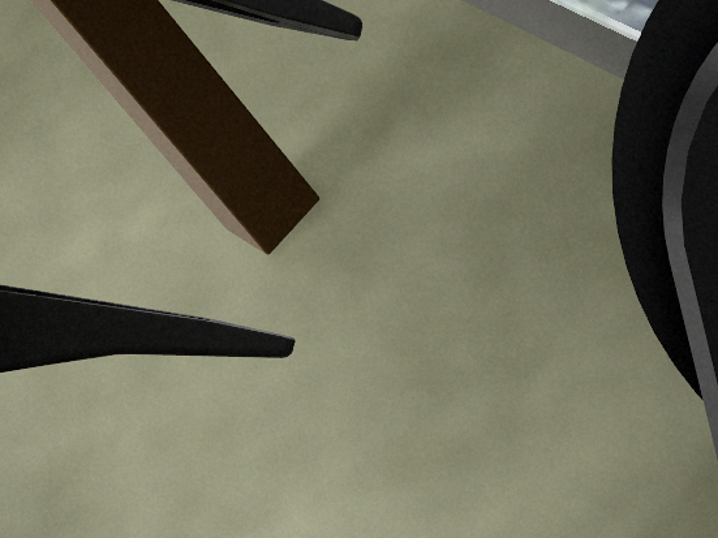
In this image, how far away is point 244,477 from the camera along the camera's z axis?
193.3cm

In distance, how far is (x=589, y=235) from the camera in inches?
75.25

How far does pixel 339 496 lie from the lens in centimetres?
188.3

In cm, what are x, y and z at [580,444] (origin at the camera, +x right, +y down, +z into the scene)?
(12.3, 9.8, 181.3)

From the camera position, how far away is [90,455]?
6.611 feet

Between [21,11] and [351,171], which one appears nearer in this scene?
[351,171]

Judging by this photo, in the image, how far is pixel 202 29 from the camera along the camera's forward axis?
2.23 metres

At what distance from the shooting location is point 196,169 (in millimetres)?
1987

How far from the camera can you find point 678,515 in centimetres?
174.5

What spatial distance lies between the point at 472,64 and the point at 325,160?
4.42 inches

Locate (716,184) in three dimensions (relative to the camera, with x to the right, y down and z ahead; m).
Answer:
(0.028, -0.007, 0.256)

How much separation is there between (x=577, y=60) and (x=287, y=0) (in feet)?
4.74

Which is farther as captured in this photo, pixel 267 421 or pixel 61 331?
pixel 267 421

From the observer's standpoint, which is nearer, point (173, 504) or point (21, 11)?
point (173, 504)

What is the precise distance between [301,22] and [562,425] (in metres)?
1.26

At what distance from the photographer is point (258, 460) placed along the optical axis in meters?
1.94

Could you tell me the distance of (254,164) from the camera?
2.01 meters

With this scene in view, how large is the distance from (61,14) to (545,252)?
31.6 cm

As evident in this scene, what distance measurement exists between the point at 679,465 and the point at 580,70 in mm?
332

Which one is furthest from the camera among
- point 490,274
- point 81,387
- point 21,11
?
point 21,11

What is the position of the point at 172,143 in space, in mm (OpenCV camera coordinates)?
(-113, -76, 1971)

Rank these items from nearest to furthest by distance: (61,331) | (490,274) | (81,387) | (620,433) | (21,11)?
1. (61,331)
2. (620,433)
3. (490,274)
4. (81,387)
5. (21,11)

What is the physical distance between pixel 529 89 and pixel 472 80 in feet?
0.16
